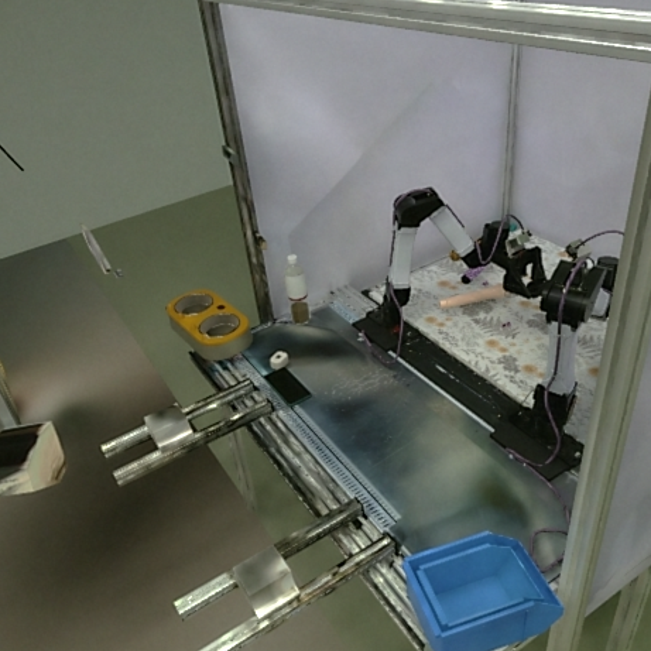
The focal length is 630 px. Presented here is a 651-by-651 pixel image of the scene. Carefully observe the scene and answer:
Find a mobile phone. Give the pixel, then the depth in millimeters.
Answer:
[281, 379], 1778 millimeters

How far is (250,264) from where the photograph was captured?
1942 mm

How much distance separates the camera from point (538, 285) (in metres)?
1.693

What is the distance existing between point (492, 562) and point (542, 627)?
135 millimetres

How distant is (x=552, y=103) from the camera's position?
2.090 meters

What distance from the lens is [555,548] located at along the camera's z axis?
1.265 m

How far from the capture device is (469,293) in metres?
2.006

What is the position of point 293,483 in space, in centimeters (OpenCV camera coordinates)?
(-7.7, 37.3, 147.6)

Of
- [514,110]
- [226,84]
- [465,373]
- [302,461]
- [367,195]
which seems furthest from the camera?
[514,110]

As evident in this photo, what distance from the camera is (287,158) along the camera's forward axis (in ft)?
6.059

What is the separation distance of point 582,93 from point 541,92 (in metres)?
0.163

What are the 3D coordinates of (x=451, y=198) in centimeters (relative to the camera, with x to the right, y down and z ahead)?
(45.6, -46.1, 227.7)

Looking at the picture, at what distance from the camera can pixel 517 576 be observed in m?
1.178

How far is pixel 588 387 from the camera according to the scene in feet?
5.397

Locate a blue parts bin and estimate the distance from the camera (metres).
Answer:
(500, 623), 1.065 metres

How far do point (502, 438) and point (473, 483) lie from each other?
0.495 ft

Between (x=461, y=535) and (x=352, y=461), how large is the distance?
0.317 m

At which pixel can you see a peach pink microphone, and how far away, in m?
[494, 291], 1.999 m

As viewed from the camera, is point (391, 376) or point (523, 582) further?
point (391, 376)

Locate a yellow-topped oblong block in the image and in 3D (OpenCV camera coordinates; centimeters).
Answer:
(225, 338), at (-30.2, 3.8, 187.7)

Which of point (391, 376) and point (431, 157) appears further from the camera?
point (431, 157)
